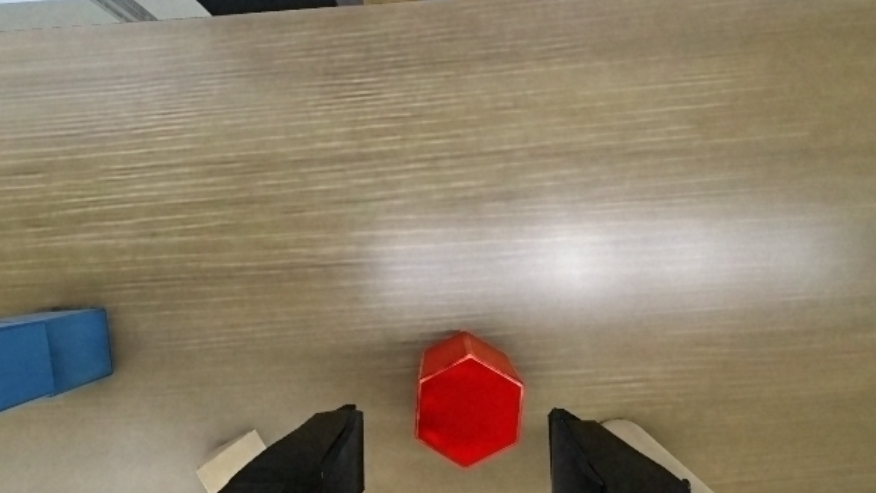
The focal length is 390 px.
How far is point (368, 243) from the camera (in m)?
0.174
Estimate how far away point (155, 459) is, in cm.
18.1
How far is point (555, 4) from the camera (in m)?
0.168
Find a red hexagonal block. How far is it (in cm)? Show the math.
Position in the image: (478, 416)
Edge pixels: (462, 467), (476, 337)
Size in the image = √((476 − 462)² + (467 − 337)²) = 131 px
True size ≈ 5.0 cm
Depth = focal length × true size / size in the image = 390 × 5.0 / 131 = 14.9 cm
